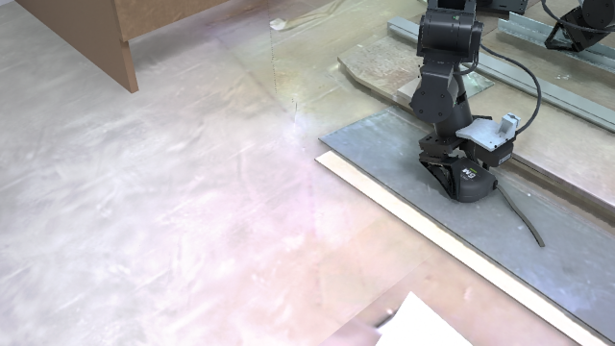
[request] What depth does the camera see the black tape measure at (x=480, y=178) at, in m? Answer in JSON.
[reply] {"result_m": 1.13}
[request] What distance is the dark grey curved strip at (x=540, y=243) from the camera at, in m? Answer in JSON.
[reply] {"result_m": 1.07}
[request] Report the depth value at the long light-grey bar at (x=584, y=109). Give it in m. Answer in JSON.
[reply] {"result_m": 1.21}
